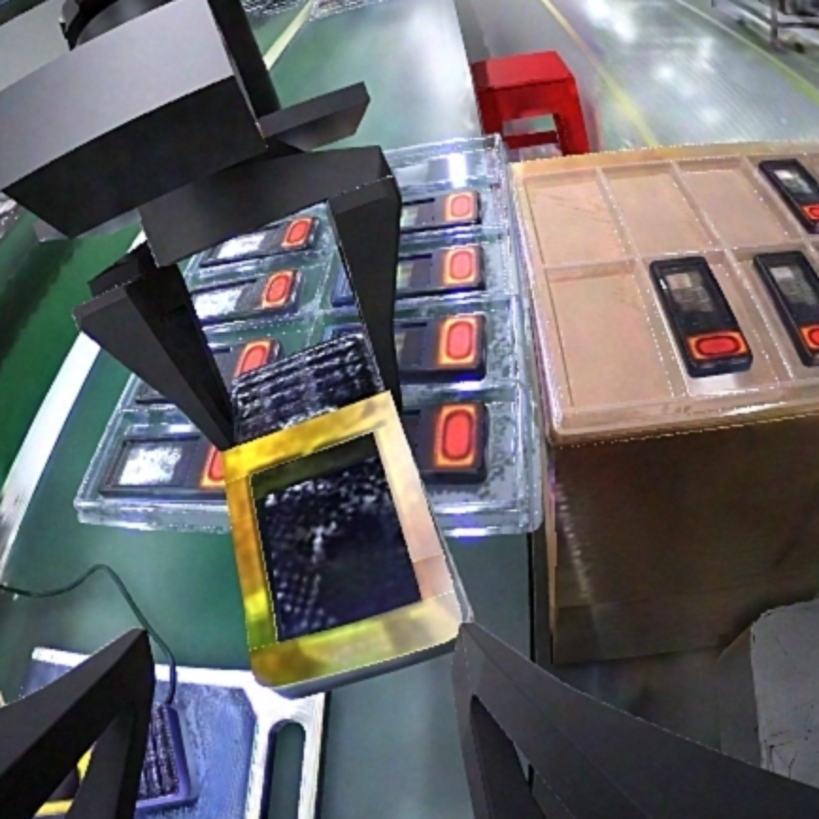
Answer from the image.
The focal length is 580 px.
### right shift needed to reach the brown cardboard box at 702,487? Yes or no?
Yes

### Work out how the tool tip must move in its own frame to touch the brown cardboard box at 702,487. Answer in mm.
314 to the right, 122 down, 269 forward

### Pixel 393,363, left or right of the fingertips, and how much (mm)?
28 to the right

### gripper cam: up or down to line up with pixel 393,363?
up

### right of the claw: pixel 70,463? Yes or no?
No

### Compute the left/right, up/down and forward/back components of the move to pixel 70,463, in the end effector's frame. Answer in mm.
214 to the left, 120 down, 346 forward

